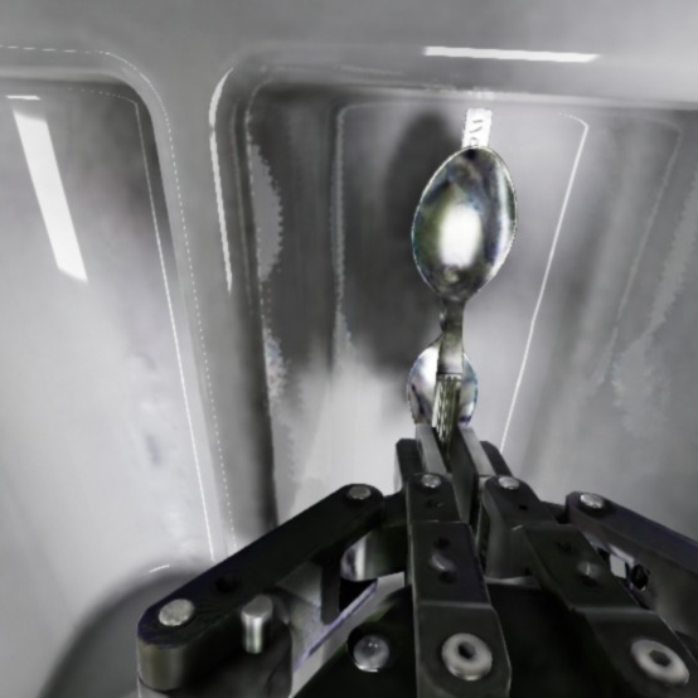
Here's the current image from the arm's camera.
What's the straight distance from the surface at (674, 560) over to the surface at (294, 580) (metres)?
Around 0.075 metres, point to point.
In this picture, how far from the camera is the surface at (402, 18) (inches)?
Its depth is about 2.5 inches.
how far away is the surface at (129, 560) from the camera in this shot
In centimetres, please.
Its depth is about 26.4 centimetres.
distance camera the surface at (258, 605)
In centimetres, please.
I'd say 8.1 centimetres.
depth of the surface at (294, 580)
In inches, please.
I'd say 3.6 inches.
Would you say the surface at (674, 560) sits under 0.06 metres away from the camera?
nope
